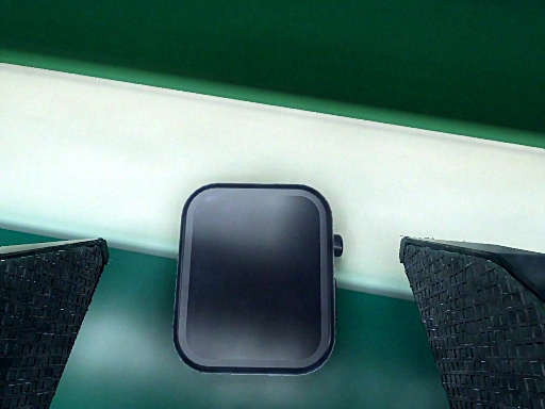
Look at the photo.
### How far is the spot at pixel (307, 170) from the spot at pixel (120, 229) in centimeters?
5.6cm

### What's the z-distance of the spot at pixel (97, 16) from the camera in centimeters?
12.0cm

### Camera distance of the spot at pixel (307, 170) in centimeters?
10.5cm

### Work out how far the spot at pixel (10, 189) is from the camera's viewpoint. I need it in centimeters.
10.4cm

